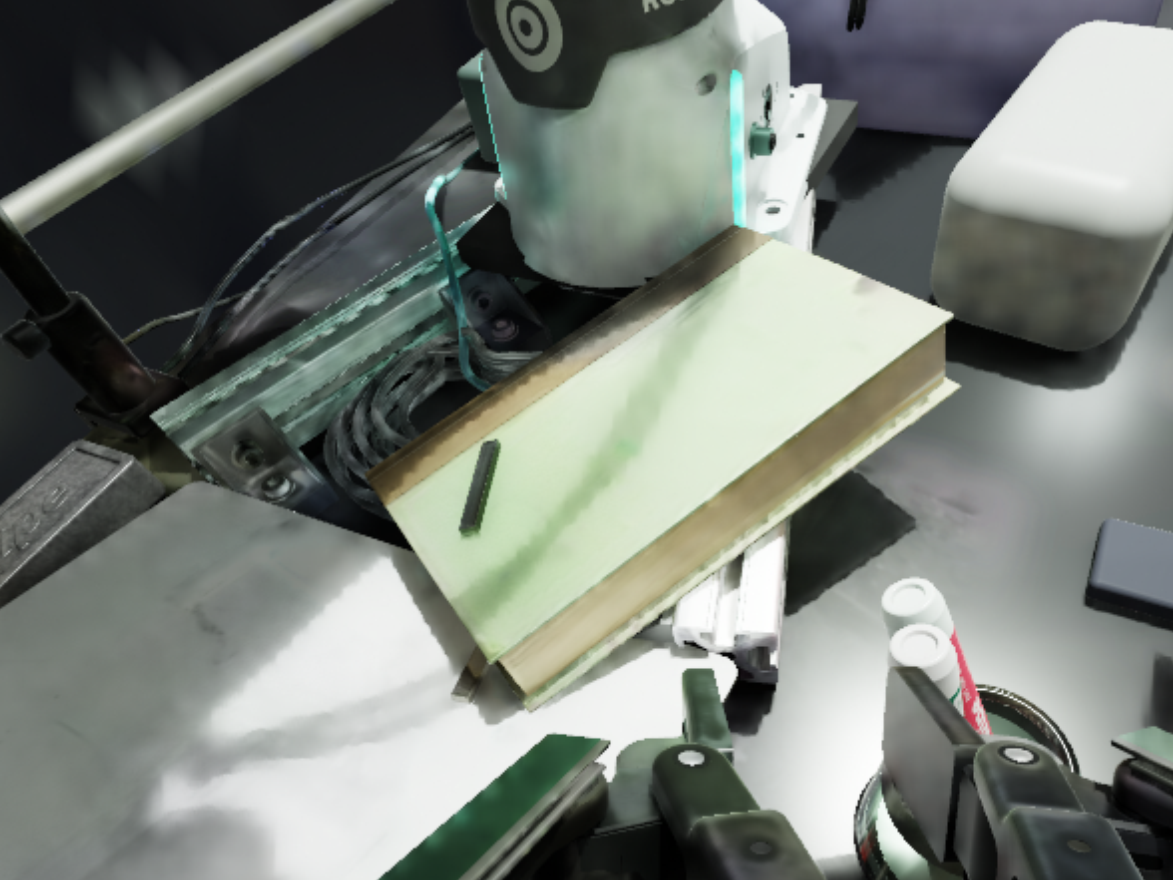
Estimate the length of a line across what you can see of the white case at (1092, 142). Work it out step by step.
Physical size ≈ 18.5 cm
Edges: (996, 330), (1152, 28)
Size in the image = √((1152 − 996)² + (330 − 28)²) = 340 px
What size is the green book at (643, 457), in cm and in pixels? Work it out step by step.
Physical size ≈ 21.5 cm
Edges: (445, 595), (890, 287)
Size in the image = √((890 − 445)² + (595 − 287)²) = 541 px
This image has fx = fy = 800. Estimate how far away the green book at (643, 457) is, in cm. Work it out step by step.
Depth = focal length × physical size / size in the image = 800 × 21.5 / 541 = 31.8 cm
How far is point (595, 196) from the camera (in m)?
0.39
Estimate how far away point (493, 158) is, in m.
0.63
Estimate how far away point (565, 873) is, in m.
0.11
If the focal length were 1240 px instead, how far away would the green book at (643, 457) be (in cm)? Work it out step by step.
Depth = focal length × physical size / size in the image = 1240 × 21.5 / 541 = 49.3 cm
